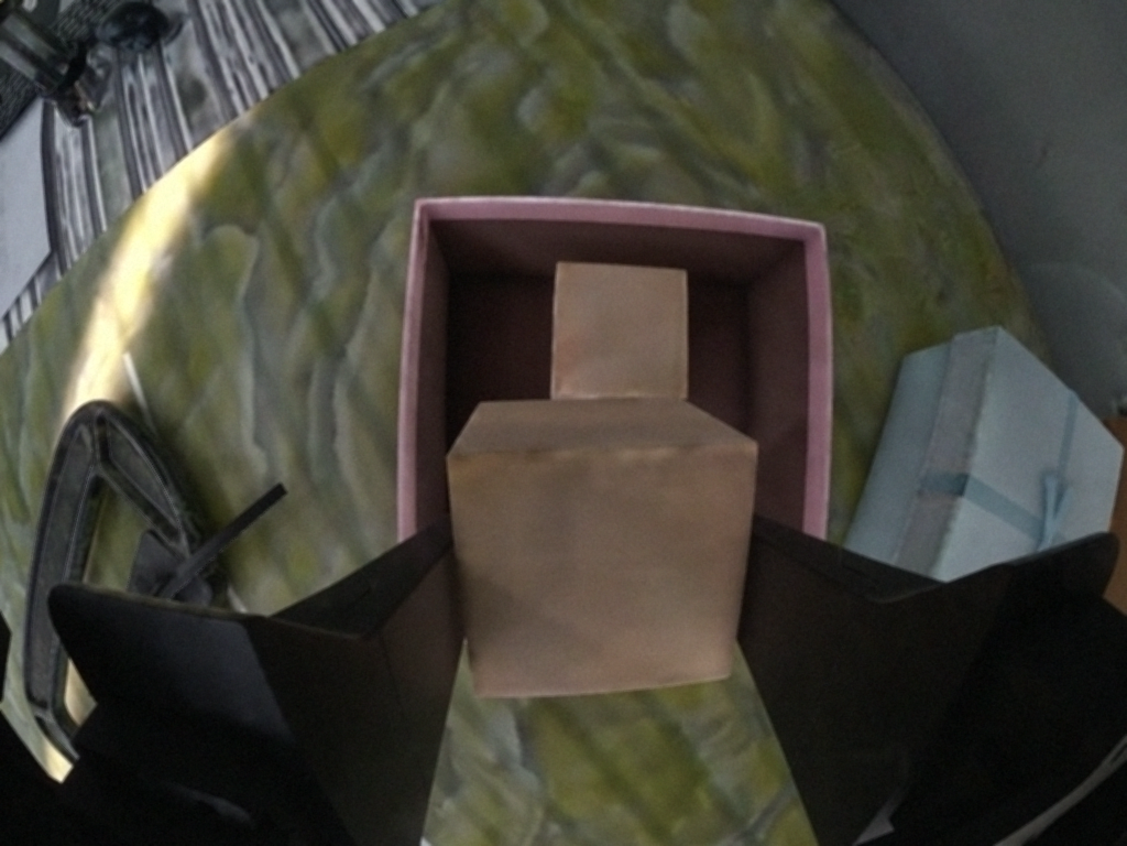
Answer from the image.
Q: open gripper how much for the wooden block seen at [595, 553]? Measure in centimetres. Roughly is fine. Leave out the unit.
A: 5
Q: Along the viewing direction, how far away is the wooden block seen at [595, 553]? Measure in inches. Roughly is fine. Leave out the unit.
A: 3
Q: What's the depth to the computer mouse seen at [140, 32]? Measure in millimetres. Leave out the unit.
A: 206
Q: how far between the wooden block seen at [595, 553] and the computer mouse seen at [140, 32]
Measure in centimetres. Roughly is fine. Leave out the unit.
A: 46
